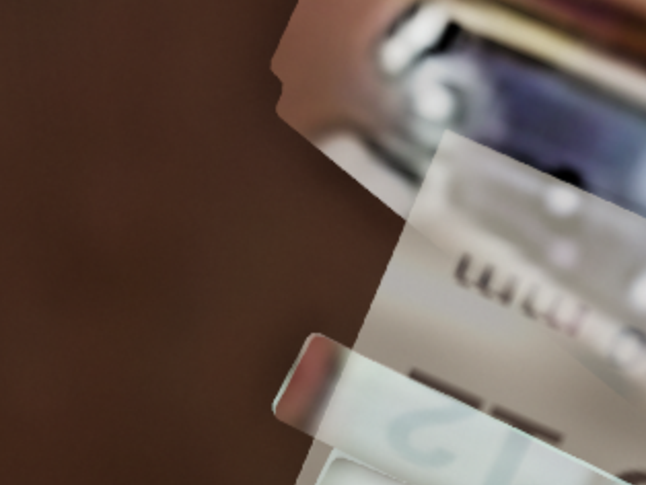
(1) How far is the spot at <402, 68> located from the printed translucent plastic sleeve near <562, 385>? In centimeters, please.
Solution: I'd say 2.8 cm.
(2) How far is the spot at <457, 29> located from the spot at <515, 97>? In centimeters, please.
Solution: I'd say 0.7 cm.
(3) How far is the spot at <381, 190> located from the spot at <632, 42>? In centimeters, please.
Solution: I'd say 2.3 cm.
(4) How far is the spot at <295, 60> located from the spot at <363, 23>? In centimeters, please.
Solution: I'd say 0.6 cm.
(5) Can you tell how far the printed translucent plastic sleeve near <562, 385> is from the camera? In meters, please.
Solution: The printed translucent plastic sleeve near <562, 385> sits about 0.090 m away.
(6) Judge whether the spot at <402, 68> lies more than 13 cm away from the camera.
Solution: no
